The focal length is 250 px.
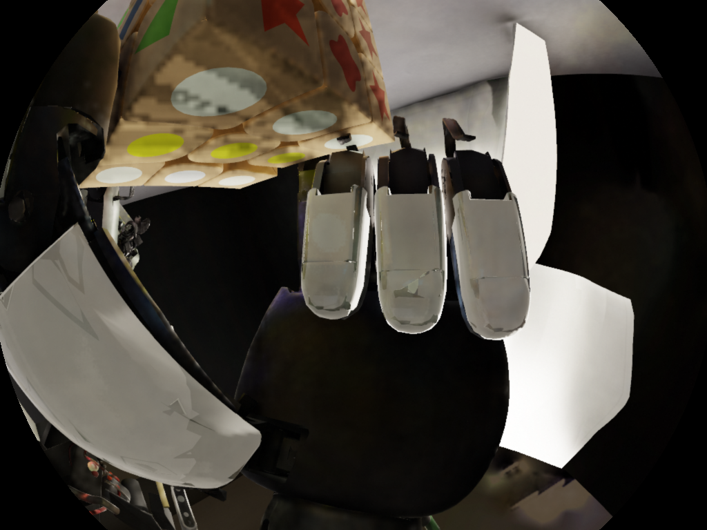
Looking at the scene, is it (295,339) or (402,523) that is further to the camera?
(295,339)

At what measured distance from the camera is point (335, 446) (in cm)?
5.1

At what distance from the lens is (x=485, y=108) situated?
0.28 m

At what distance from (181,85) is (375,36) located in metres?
0.23

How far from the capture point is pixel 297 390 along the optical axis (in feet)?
0.21

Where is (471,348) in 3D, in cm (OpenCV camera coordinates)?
(3.6, 2.5, 6.7)

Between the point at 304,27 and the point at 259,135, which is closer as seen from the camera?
the point at 304,27

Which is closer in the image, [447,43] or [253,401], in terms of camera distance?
[253,401]

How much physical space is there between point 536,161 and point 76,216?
0.28 m

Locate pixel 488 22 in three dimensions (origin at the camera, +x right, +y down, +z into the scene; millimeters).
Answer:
(121, -218, 123)

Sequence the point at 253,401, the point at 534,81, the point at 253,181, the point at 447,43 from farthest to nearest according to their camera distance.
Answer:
the point at 447,43
the point at 534,81
the point at 253,181
the point at 253,401

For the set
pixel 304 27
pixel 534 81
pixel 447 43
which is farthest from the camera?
pixel 447 43

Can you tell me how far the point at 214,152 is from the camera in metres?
0.07

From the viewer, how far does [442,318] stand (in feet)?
0.25

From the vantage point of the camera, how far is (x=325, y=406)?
60 millimetres

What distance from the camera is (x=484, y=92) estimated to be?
270mm

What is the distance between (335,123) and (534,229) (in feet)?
0.78

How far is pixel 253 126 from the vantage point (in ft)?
0.18

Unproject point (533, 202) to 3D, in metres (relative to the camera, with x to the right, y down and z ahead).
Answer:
(0.176, -0.061, 0.195)

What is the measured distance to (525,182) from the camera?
0.19 m

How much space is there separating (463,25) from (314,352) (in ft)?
0.91

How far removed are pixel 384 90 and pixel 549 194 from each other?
0.21 m

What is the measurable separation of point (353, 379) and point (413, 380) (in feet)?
0.06
